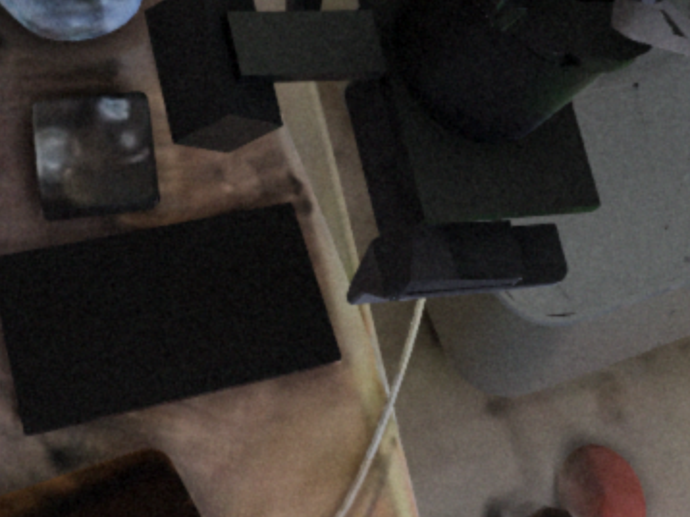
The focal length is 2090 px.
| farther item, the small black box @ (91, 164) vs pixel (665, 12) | small black box @ (91, 164) |
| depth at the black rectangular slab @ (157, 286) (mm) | 826 |
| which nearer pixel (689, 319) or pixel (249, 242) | pixel (249, 242) |
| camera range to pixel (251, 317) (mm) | 826 |
